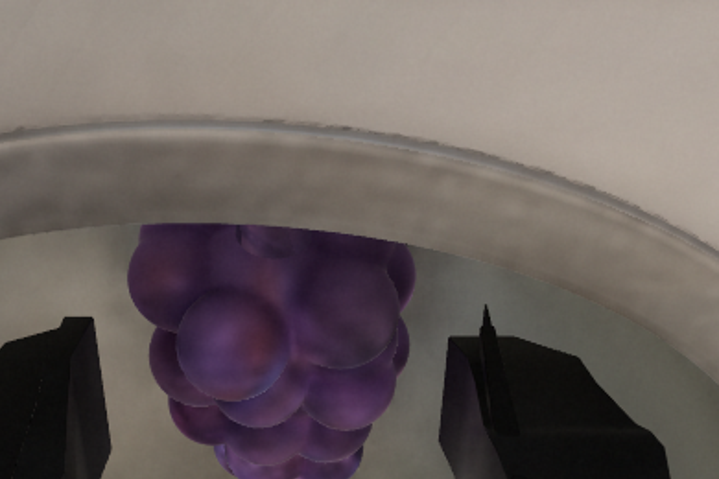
[request] Tell me the distance between the camera and point (382, 443).
(A) 0.989 m
(B) 0.457 m
(C) 2.143 m
(D) 0.211 m
[reply] (D)
[request] Estimate the straight-line distance from the gripper tips to point (432, 371).
(A) 0.122 m
(B) 0.057 m
[reply] (B)
[request] Relative to my gripper, is point (382, 443) on the left or the right?
(A) right
(B) left
[reply] (A)
